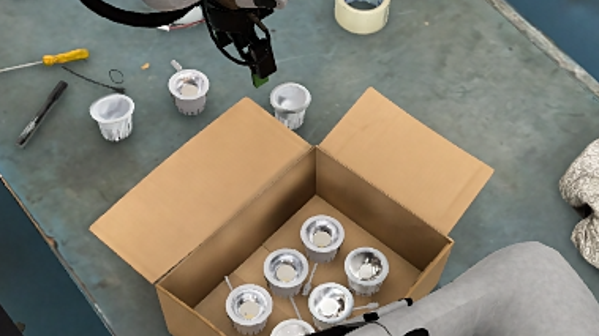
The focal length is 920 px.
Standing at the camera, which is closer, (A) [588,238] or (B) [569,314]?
(B) [569,314]

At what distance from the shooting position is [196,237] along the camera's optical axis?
4.178 feet

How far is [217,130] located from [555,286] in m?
0.841

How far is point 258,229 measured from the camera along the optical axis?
4.524 feet

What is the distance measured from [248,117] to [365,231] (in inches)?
10.04

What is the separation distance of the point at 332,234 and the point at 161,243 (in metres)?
0.267

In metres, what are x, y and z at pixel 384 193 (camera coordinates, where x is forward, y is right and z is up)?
(1.321, 0.124, -0.037)

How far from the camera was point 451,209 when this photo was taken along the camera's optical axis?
1.294 m

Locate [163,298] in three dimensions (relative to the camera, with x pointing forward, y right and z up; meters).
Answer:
(1.245, -0.181, -0.177)

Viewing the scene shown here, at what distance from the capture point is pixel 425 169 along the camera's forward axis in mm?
1326

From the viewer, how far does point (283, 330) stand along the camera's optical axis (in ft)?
4.215

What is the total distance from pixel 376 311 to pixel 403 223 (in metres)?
0.765

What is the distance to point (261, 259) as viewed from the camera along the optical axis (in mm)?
1406

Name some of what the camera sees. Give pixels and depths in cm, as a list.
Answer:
- small white light fixture [294,101]: 154.5 cm
- white led fixture [247,303]: 131.9 cm

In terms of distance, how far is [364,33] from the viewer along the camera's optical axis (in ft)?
5.568

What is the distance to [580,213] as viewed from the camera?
1.467m
